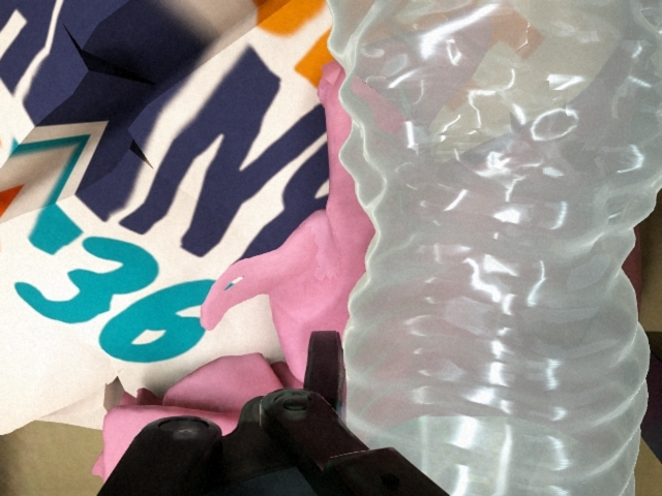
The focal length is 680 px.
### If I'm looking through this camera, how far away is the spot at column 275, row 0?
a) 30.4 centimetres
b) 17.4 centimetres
b)

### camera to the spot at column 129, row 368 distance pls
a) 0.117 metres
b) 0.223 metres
b)

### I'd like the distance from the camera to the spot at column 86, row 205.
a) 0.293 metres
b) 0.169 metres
b)

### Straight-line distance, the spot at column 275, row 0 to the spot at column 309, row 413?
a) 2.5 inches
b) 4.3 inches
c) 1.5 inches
b)

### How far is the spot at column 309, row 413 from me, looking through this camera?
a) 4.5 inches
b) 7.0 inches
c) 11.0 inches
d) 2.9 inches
a)

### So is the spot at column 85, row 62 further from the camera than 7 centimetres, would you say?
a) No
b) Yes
b)

